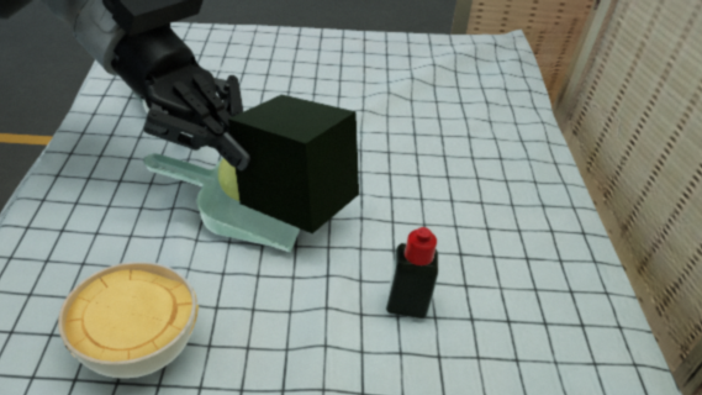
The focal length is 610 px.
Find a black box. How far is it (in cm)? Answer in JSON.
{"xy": [299, 157], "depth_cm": 59.0}
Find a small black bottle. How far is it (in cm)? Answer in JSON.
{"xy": [411, 303], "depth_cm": 60.5}
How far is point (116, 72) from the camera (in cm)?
64.2
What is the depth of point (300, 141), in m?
0.580
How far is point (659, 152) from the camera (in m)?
0.902
